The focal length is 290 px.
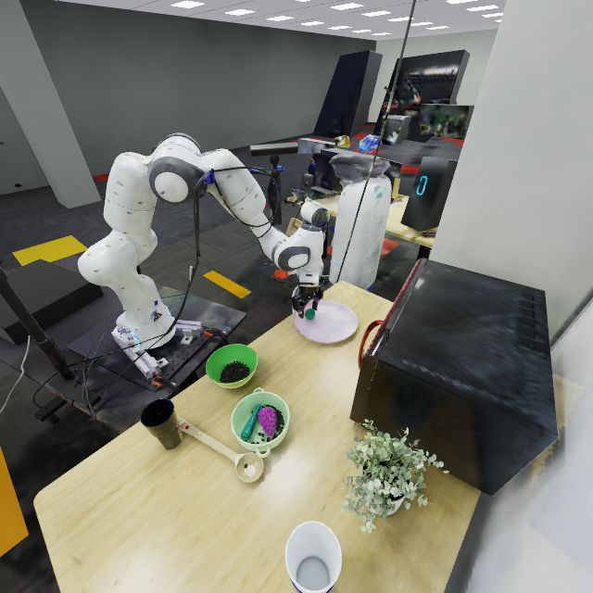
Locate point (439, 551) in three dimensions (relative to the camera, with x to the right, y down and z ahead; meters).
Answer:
(0.287, 0.512, 0.590)

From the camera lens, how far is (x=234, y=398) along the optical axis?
2.902ft

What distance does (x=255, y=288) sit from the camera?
9.164ft

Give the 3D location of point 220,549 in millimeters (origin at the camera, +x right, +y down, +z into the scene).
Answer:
(-156, 516, 600)

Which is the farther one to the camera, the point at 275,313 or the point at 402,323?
the point at 275,313

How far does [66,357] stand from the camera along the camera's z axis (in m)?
1.065

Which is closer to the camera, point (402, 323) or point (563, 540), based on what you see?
point (563, 540)

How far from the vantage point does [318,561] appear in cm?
57.9

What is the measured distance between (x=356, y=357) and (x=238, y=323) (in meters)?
0.498

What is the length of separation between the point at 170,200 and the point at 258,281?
224.1 cm

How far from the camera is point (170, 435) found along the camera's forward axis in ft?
2.395

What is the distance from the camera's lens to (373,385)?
0.666m

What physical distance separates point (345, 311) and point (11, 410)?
2119 mm

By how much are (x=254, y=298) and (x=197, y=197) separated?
6.722 feet

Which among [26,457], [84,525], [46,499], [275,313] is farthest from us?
[275,313]

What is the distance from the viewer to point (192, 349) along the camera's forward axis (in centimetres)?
107.5

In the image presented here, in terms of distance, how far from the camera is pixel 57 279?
1304mm
